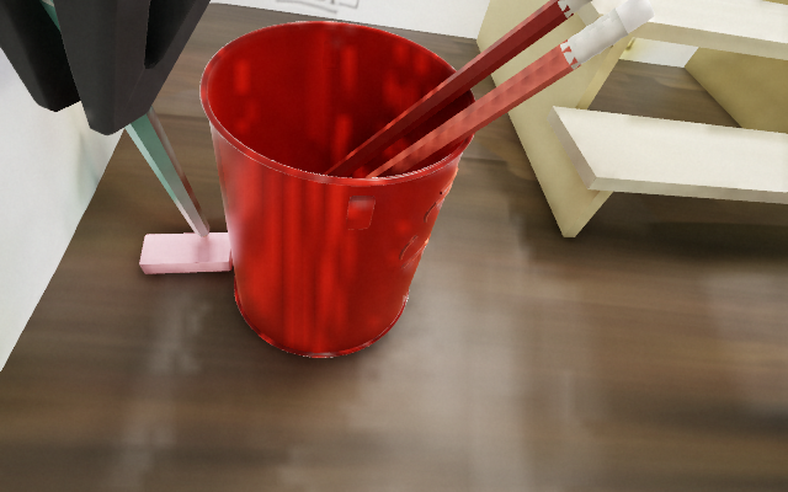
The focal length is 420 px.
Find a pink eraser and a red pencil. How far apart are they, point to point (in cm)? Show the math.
Pink eraser: pixel (206, 260), depth ≈ 22.4 cm
Red pencil: pixel (624, 19), depth ≈ 10.3 cm
Gap across the image ≈ 17.1 cm
Depth gap = 22.4 - 10.3 = 12.1 cm
Distance = sqrt(gap across the image^2 + depth gap^2) = sqrt(17.1^2 + 12.1^2) = 20.9 cm
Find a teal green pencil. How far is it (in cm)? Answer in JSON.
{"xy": [166, 159], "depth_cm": 12.3}
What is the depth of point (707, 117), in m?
0.431
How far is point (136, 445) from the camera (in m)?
0.176
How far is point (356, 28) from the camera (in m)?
0.177
